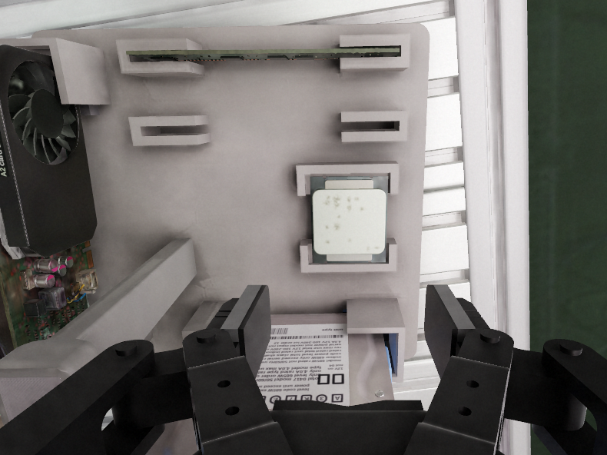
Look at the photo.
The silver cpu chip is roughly 4.4 centimetres across.
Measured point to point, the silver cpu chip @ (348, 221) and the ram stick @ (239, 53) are 10.4 centimetres apart.
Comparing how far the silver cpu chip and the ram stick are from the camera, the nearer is the ram stick.
